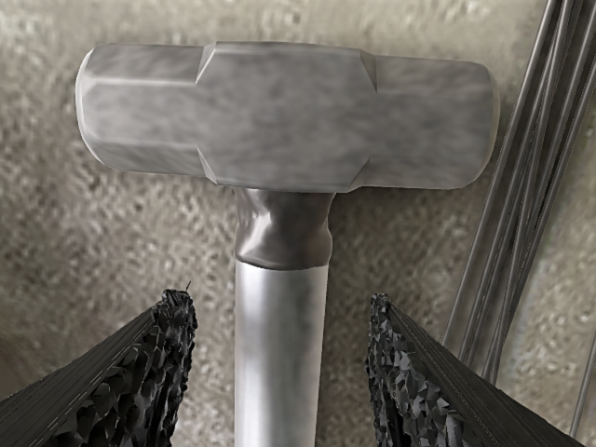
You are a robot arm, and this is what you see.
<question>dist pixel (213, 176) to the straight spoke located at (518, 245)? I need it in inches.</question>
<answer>Straight line: 3.3 in.</answer>
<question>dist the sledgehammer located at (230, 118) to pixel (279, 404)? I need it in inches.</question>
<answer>Straight line: 2.8 in.</answer>
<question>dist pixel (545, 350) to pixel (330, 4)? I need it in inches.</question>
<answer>Straight line: 4.7 in.</answer>
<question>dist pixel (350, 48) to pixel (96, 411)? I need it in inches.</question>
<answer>Straight line: 2.8 in.</answer>
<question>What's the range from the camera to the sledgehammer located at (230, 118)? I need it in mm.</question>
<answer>It's about 81 mm away.</answer>
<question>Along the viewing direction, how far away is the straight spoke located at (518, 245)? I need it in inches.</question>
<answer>The straight spoke located at (518, 245) sits about 4.4 in away.</answer>
